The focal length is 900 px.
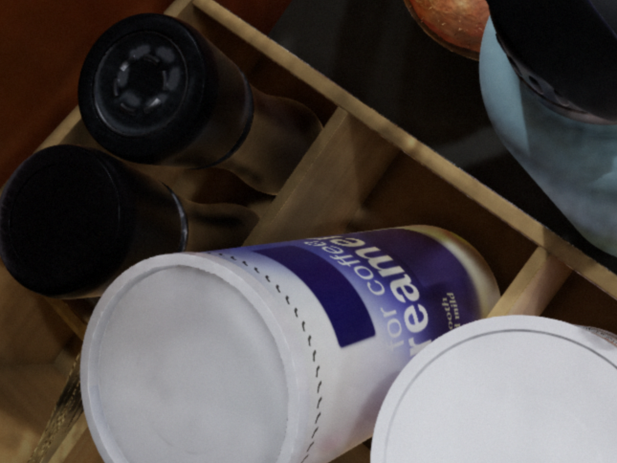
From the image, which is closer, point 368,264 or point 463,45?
point 368,264

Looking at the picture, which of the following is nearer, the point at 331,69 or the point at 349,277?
the point at 349,277

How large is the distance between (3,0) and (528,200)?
9.60 inches

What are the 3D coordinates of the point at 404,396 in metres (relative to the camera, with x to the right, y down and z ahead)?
(0.025, 0.043, 0.236)

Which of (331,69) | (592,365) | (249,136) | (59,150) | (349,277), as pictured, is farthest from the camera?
(331,69)

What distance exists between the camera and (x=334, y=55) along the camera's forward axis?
467mm

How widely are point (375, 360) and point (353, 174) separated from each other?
0.470 ft

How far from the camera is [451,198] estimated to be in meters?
0.425

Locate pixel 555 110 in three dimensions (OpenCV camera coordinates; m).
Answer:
(0.056, -0.027, 0.203)

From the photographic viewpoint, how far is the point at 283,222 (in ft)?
1.258

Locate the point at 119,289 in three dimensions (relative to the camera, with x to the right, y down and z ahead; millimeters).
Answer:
(-56, 17, 269)

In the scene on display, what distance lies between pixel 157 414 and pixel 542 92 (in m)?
0.148

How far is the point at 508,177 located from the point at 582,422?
0.219 m

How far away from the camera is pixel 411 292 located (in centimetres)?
32.1

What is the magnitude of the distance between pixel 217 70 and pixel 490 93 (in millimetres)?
127

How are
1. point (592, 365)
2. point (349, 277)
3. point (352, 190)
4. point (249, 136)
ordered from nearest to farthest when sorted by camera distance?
point (592, 365), point (349, 277), point (249, 136), point (352, 190)

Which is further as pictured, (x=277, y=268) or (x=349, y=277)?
(x=349, y=277)

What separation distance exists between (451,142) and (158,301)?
0.215m

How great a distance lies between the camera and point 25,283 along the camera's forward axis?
1.081 feet

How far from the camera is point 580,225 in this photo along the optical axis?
0.321 meters

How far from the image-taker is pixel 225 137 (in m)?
0.347

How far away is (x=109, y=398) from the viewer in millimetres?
278

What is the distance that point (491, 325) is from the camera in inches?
9.02
